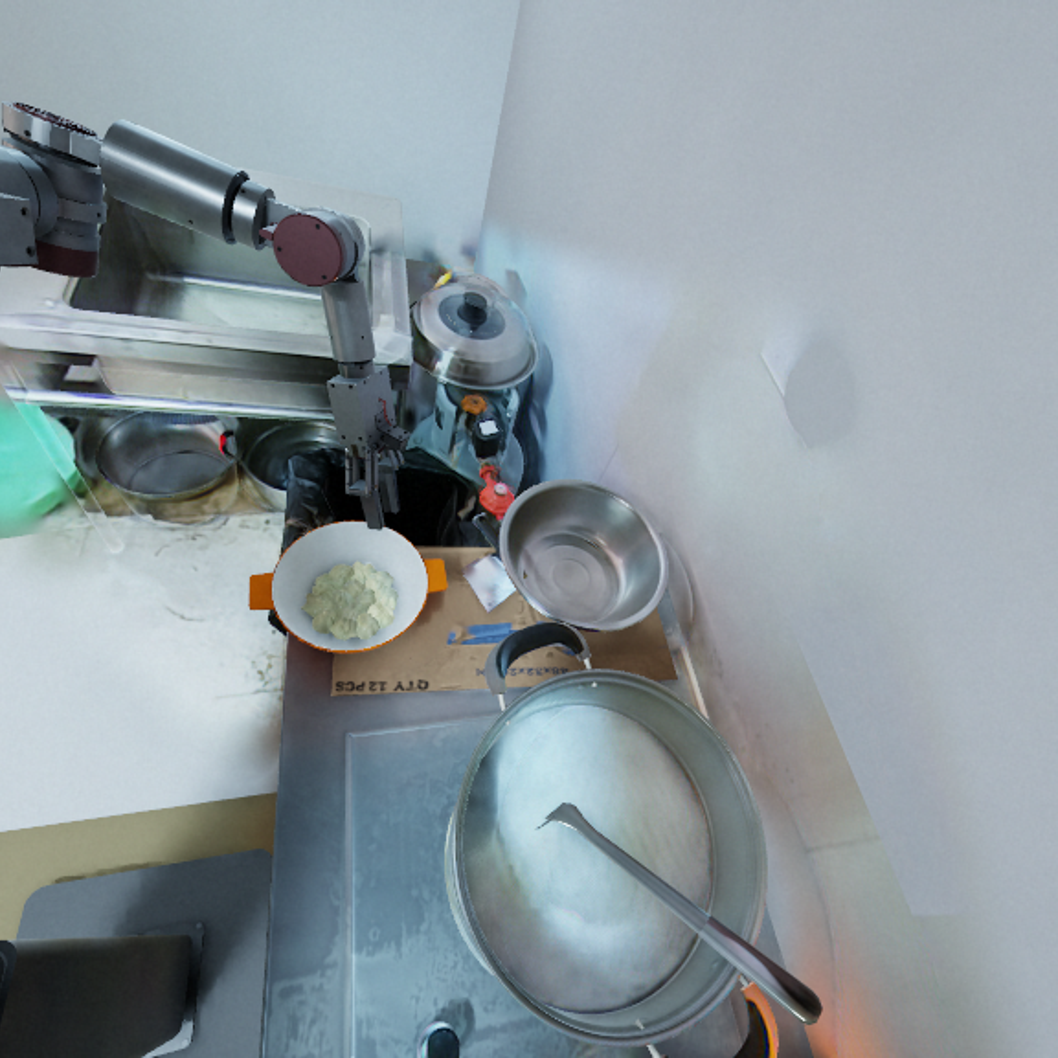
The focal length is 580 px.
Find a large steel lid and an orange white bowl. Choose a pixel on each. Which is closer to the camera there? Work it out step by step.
Large steel lid: pixel (478, 315), depth ≈ 131.4 cm
Orange white bowl: pixel (287, 572), depth ≈ 78.5 cm
Depths: 78.5 < 131.4
Closer to the camera: orange white bowl
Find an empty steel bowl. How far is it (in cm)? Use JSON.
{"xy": [608, 555], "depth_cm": 100.4}
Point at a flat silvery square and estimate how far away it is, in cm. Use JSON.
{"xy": [478, 577], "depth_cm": 91.1}
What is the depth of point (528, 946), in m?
0.520
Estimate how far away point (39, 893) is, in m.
1.108
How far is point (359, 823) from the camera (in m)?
0.683
